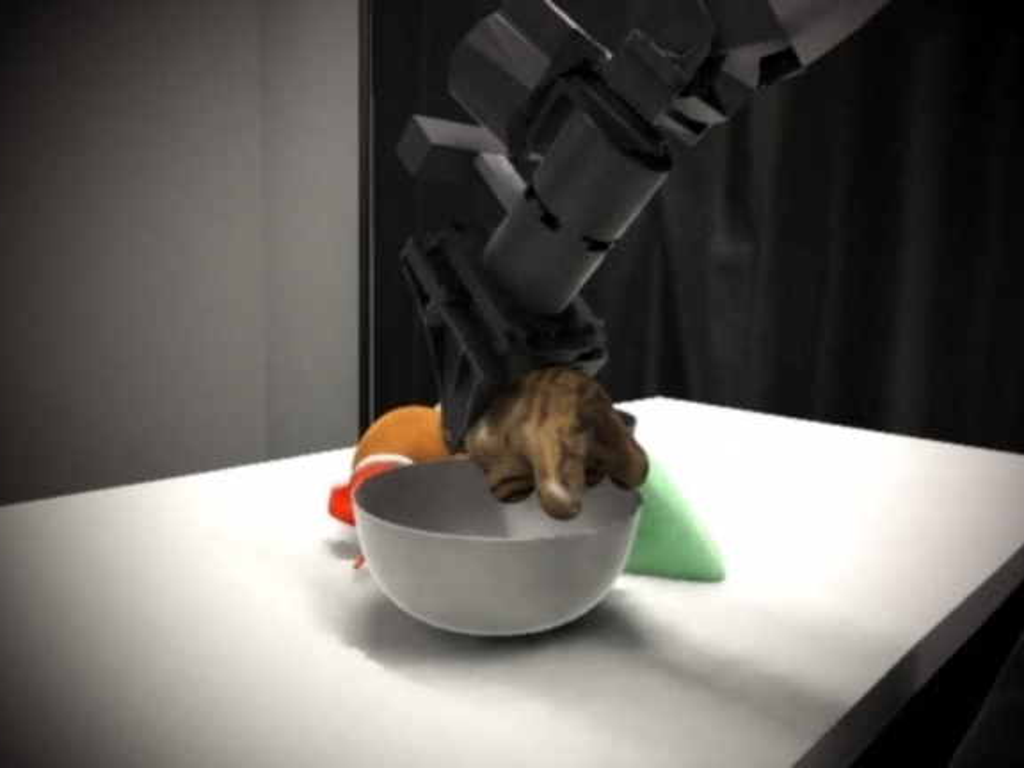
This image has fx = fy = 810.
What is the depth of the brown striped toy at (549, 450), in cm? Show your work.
Actual span ≈ 8.5 cm
Opposite edges: (490, 490), (614, 407)
Apparent span = sqrt((614 - 490)^2 + (490 - 407)^2) = 149 px
Depth = focal length * actual span / apparent span = 810 * 8.5 / 149 = 46.2 cm
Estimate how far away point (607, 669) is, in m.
0.413
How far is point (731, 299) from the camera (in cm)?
143.2
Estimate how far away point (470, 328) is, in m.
0.448
